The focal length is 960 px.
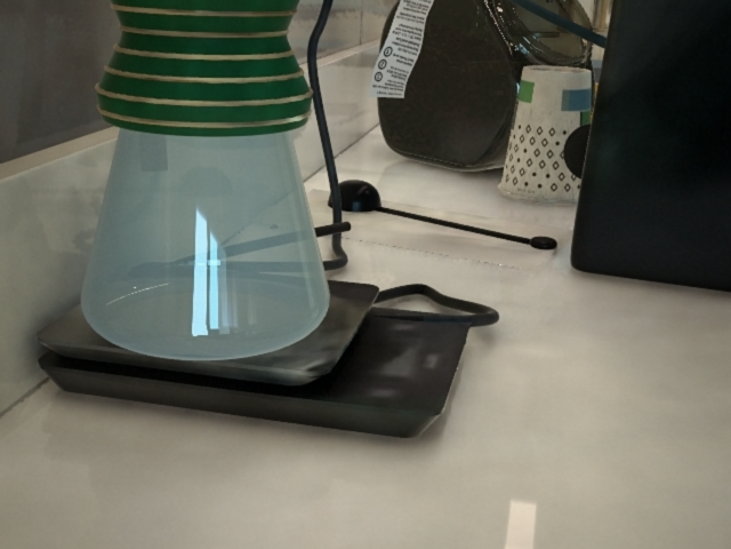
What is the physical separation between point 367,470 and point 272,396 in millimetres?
54

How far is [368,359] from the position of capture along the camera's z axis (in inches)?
18.12

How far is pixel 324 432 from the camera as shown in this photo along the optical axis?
42.5cm

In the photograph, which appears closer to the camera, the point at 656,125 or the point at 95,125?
the point at 95,125

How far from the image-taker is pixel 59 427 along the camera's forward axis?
0.419m

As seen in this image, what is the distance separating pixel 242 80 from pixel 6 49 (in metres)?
0.122

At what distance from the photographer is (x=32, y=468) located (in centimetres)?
38.5

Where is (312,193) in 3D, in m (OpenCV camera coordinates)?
(-0.047, -0.071, 0.847)

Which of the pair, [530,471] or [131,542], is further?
[530,471]

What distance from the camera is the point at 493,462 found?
40.6cm

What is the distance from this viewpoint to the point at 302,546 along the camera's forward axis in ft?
1.122

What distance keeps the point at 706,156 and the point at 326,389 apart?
324 millimetres

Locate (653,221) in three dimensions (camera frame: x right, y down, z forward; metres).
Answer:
(0.190, -0.035, 0.634)

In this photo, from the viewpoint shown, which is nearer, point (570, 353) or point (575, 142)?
point (570, 353)

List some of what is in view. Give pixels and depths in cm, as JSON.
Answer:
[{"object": "black coffee scoop", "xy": [351, 192], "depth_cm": 79.2}, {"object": "pour-over coffee maker", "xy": [193, 273], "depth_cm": 40.1}]

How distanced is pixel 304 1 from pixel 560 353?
0.510m

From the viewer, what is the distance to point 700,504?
380mm

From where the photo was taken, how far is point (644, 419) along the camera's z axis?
17.78 inches
